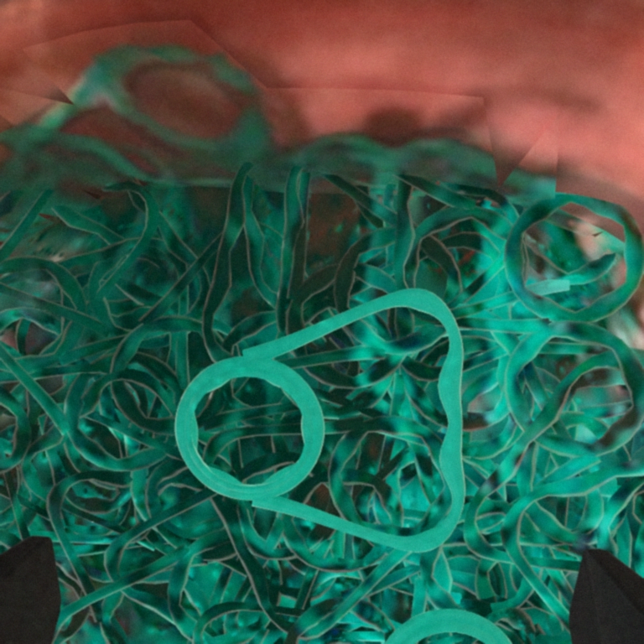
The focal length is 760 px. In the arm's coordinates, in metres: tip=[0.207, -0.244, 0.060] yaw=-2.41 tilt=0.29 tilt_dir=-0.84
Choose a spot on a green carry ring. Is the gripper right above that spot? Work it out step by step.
Green carry ring: at (214, 374)
Where the gripper would land: (327, 408)
Gap right in the picture ≈ -0.024 m
Gap up in the picture ≈ 0.016 m
Picture right, in the arm's axes = (cos(yaw), sin(yaw)) = (cos(-2.41), sin(-2.41)) = (-0.744, -0.668)
Picture up, in the arm's axes = (-sin(yaw), cos(yaw)) = (0.668, -0.744)
Move = gap right * picture right + gap up * picture up = -0.024 * (-0.744, -0.668) + 0.016 * (0.668, -0.744) = (0.029, 0.004) m
Goal = tip + move = (0.207, -0.244) + (0.029, 0.004) = (0.236, -0.240) m
Distance to move = sqrt(0.029^2 + 0.004^2) = 0.029 m
Lined up (within 0.02 m)? 0.029 >= 0.02, so no
